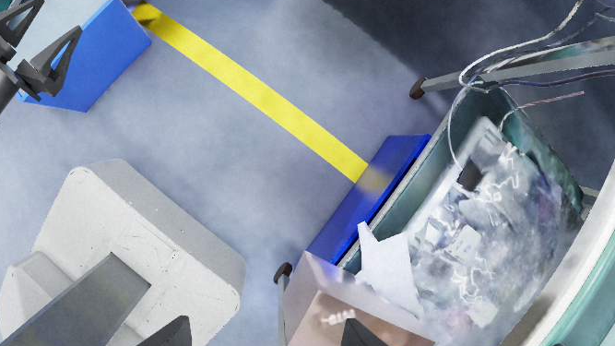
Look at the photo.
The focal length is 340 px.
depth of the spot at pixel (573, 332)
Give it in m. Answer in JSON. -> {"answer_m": 0.167}
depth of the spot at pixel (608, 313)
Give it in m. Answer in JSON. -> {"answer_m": 0.166}
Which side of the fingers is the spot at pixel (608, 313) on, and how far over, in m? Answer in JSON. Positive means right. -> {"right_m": 0.283}
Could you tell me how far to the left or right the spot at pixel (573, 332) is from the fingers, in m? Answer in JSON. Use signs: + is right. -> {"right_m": 0.235}
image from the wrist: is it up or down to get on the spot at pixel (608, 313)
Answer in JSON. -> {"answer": "down"}
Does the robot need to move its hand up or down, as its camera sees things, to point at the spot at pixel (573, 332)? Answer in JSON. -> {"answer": "down"}
